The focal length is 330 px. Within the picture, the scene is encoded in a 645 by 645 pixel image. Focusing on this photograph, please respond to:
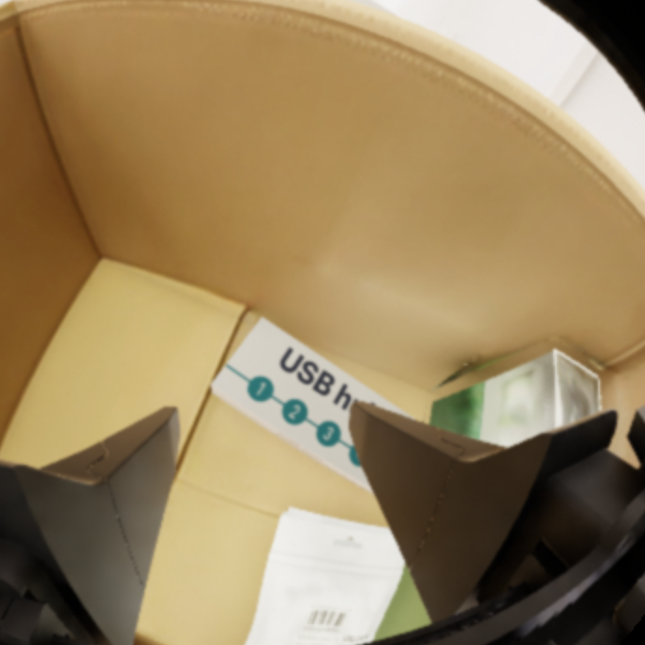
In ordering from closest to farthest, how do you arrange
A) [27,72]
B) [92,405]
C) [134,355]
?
[27,72], [92,405], [134,355]

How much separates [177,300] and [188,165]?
0.504ft

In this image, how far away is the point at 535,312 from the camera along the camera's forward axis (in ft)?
0.609

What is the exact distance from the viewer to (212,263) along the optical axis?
0.232 m

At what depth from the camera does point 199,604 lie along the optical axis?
0.604ft

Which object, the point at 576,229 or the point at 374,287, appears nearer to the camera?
the point at 576,229

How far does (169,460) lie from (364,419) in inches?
2.27

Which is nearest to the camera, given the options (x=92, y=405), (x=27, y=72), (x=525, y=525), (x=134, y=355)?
(x=525, y=525)

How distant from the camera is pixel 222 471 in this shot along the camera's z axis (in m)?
0.238

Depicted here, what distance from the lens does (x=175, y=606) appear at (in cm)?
17.7

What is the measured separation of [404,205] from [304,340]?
0.174 metres

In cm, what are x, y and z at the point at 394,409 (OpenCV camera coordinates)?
(6.1, 7.1, 26.5)

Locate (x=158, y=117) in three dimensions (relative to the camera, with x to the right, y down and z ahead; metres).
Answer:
(-0.081, -0.109, 0.136)

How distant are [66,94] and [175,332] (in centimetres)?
21.1

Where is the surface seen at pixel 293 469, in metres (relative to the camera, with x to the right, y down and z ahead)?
(-0.021, 0.121, 0.256)

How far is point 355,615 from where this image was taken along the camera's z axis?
0.185m

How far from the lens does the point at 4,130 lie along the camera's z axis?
0.105m

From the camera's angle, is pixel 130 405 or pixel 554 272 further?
pixel 130 405

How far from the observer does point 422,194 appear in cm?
14.9

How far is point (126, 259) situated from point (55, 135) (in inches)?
5.49

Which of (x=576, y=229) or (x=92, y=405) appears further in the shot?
(x=92, y=405)

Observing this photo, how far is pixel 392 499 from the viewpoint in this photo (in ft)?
0.263

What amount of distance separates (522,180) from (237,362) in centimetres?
21.5
